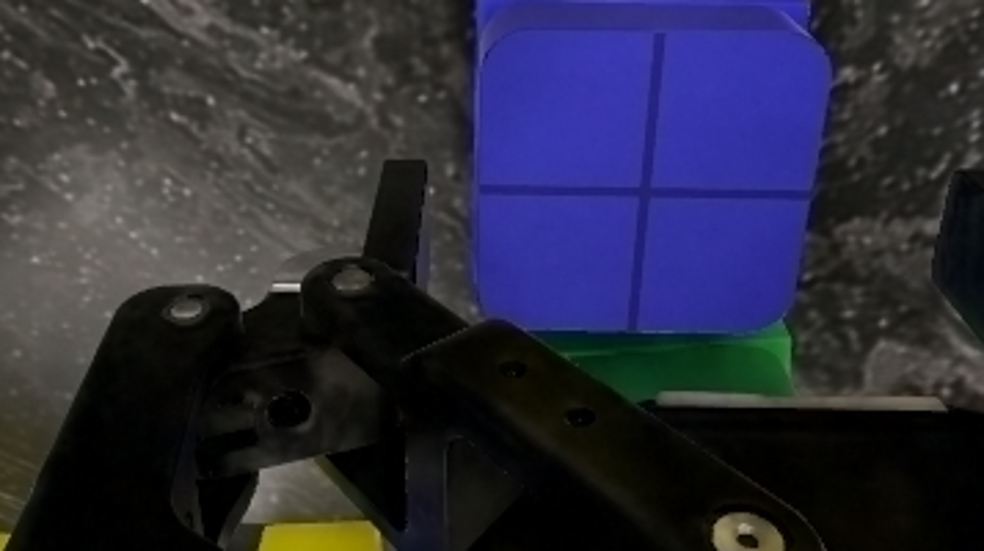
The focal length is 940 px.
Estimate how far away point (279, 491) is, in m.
0.248
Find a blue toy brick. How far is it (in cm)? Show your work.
Location: (588, 84)
Edge pixels: (474, 151), (818, 157)
Size in the image = sqrt((818 - 474)**2 + (157 - 151)**2) = 344 px
Physical size ~ 6.1 cm
Distance = focal length * physical size / size in the image = 940 * 6.1 / 344 = 16.7 cm
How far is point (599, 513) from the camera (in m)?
0.076
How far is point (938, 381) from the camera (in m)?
0.232
